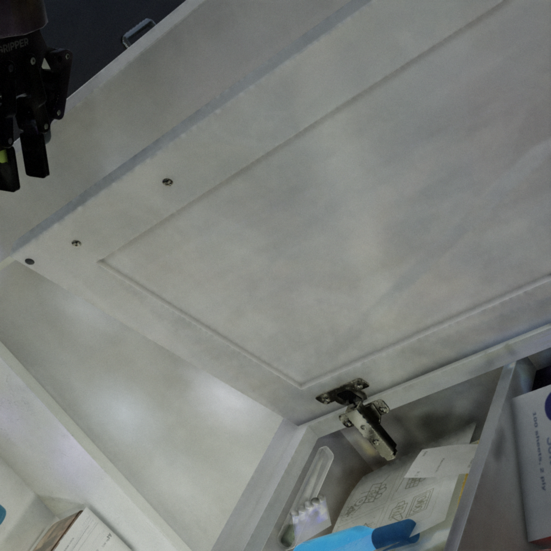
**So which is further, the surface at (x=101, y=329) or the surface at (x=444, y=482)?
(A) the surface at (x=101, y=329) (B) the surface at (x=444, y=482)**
(A)

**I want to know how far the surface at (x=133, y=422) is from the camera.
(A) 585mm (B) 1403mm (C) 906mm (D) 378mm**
(B)

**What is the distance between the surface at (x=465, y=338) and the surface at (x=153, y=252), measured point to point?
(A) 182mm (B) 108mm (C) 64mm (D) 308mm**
(D)

